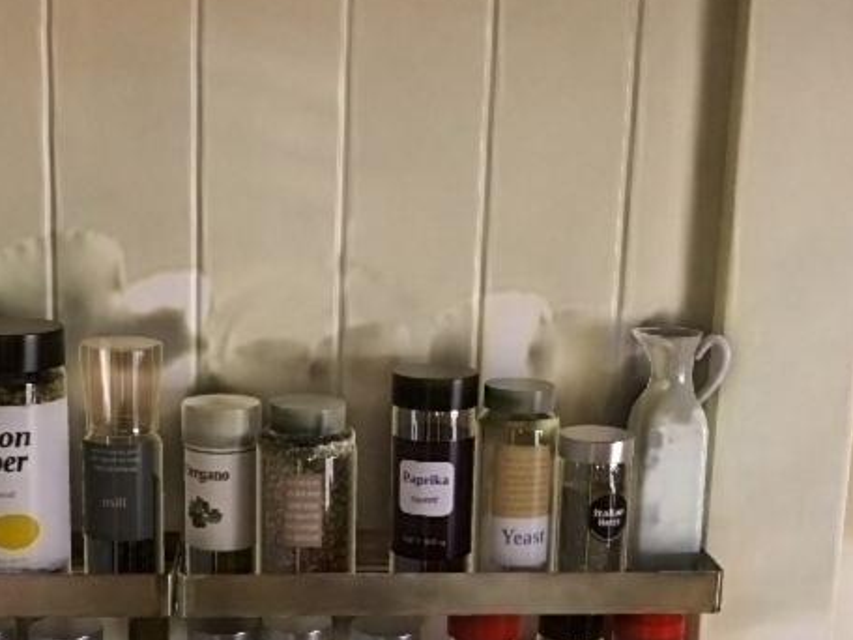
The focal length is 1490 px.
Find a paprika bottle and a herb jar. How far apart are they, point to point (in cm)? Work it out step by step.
Paprika bottle: pixel (433, 438), depth ~ 83.6 cm
Herb jar: pixel (599, 472), depth ~ 83.2 cm
Gap across the image ~ 9.5 cm
Depth gap = 83.6 - 83.2 = 0.4 cm
Total distance = sqrt(gap across the image**2 + depth gap**2) = sqrt(9.5**2 + 0.4**2) = 9.5 cm
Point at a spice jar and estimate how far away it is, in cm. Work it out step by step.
Position in the image: (303, 455)
Opposite edges: (256, 484), (354, 484)
Span in the image = 354 - 256 = 98 px
Actual span ~ 5.5 cm
Distance = focal length * actual span / span in the image = 1490 * 5.5 / 98 = 83.6 cm
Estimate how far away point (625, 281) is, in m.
0.896
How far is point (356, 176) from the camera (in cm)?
86.7
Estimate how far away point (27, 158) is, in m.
0.848
